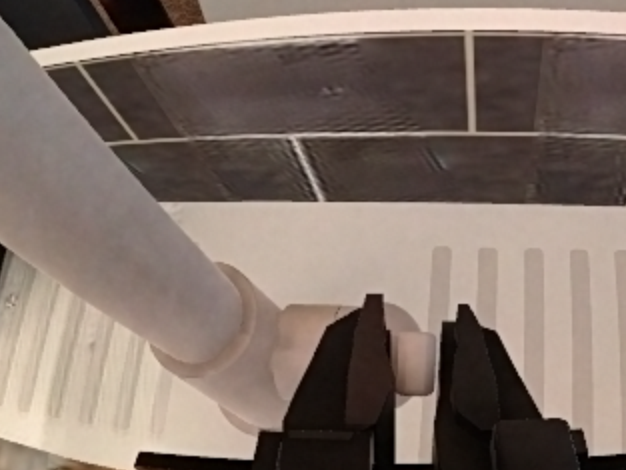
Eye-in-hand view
Does the spot at pixel [259, 299] fall at a range of less than 24 centimetres from the camera? (Y/N)
Answer: Y.
I'd like to know how much farther the spot at pixel [181, 13] is than the spot at pixel [319, 353] from where the camera is. Give it in cm.
Answer: 107 centimetres.
How far is the spot at pixel [253, 385] from me, looking through this camera in cm?
Answer: 17 centimetres.
Which is nearest the camera out of the spot at pixel [87, 155] and the spot at pixel [197, 19]?
Answer: The spot at pixel [87, 155].
what depth is the spot at pixel [157, 227] at
Give it in cm.
Answer: 12 centimetres.
how far is the spot at pixel [253, 385] from the spot at pixel [319, 353] in real life
Give it in cm.
Answer: 7 centimetres.
